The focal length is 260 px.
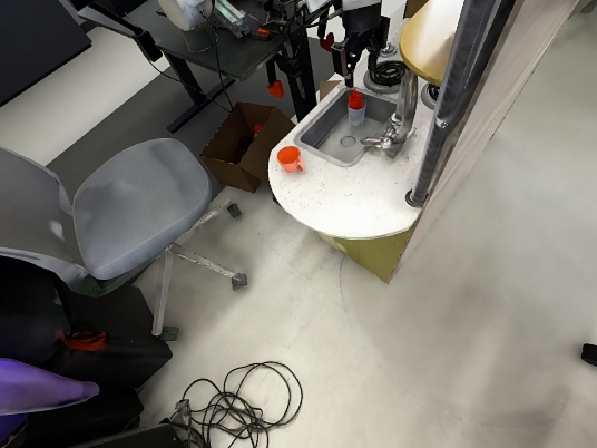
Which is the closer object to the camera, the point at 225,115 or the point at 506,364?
the point at 506,364

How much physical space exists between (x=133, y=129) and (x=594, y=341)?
2504 millimetres

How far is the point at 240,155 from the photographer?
1457 mm

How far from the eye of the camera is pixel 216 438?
883 millimetres

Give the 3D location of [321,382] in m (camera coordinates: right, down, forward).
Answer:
(0.066, 0.537, 0.911)

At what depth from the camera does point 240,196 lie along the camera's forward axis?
4.354 ft

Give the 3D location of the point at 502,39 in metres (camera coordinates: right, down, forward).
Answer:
(0.174, -0.161, 0.232)

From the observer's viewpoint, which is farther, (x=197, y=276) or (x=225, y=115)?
(x=225, y=115)

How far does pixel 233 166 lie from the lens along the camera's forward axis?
3.772ft

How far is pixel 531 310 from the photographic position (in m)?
0.92

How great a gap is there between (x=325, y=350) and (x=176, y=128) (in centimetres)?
157.5

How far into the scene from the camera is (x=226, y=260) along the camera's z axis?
1.18 metres

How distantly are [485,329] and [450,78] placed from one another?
0.90m

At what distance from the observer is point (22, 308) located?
58.3 cm

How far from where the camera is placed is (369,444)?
0.82 metres

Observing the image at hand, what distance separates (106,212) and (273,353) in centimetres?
75.7

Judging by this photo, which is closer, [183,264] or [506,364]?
[506,364]
